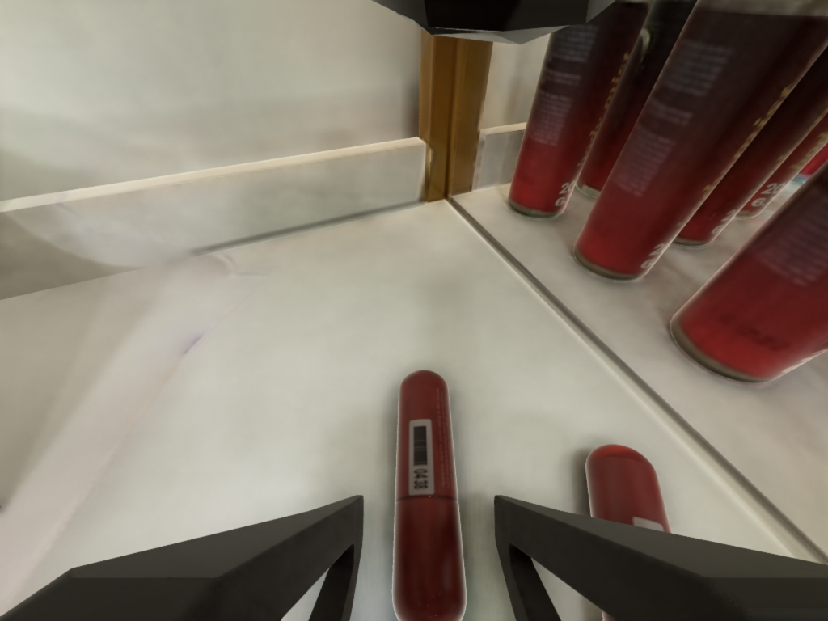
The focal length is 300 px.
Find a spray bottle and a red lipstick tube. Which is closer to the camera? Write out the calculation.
Spray bottle: at (703, 101), depth ≈ 12.3 cm
Red lipstick tube: at (417, 498), depth ≈ 9.4 cm
Compare the depths: 9.4 < 12.3
Closer: red lipstick tube
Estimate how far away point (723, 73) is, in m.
0.116
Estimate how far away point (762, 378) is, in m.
0.138
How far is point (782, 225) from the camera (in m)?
0.114
